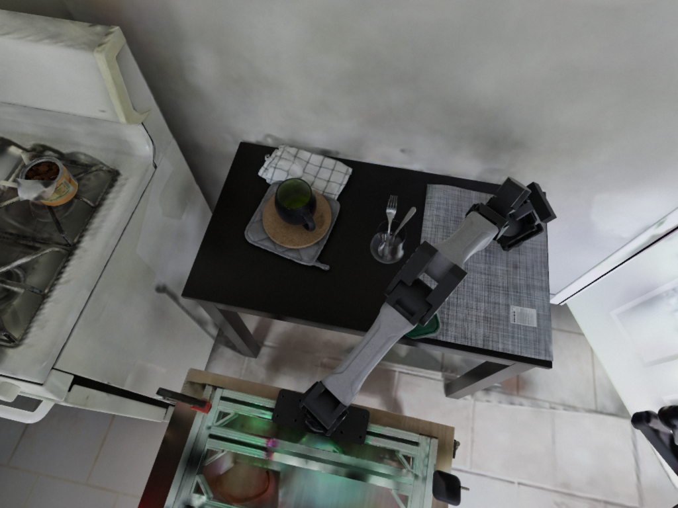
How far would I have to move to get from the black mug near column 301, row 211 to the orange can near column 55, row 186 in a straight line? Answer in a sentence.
As the crow flies, the black mug near column 301, row 211 to the orange can near column 55, row 186 is 51.1 centimetres.
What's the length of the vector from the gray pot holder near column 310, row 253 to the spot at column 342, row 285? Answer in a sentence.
The estimated distance from the spot at column 342, row 285 to the gray pot holder near column 310, row 253 is 11.8 centimetres.
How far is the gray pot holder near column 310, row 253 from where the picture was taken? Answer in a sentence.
From the look of it, the gray pot holder near column 310, row 253 is 105.1 centimetres from the camera.
